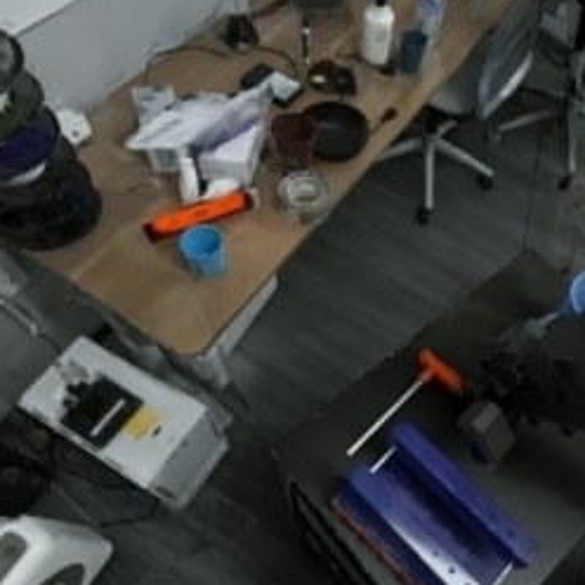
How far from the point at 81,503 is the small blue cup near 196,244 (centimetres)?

95

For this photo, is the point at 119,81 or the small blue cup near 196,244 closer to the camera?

small blue cup near 196,244

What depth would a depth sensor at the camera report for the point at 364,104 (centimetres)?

130

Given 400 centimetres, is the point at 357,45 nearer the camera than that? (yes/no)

yes

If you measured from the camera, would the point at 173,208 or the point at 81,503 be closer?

point at 173,208

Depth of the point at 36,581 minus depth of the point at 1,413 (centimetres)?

-54

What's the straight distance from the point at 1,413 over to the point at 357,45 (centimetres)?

148

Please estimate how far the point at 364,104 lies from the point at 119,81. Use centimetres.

61

